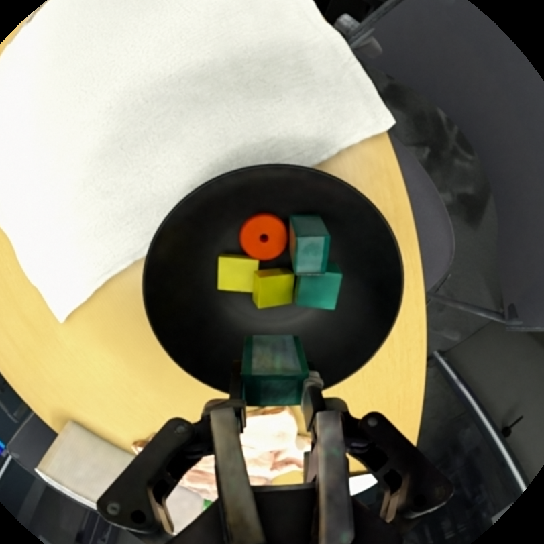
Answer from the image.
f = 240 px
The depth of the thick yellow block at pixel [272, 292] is 7 in.
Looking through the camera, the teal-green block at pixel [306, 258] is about 6 in away.
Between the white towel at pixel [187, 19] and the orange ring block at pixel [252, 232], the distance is 8 in.
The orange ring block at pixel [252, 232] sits 7 in from the camera.
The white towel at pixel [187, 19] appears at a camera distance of 4 in.
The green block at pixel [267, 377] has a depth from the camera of 4 in.
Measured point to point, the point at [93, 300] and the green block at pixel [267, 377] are 9 in apart.
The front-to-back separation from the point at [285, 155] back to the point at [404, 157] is 8 in.
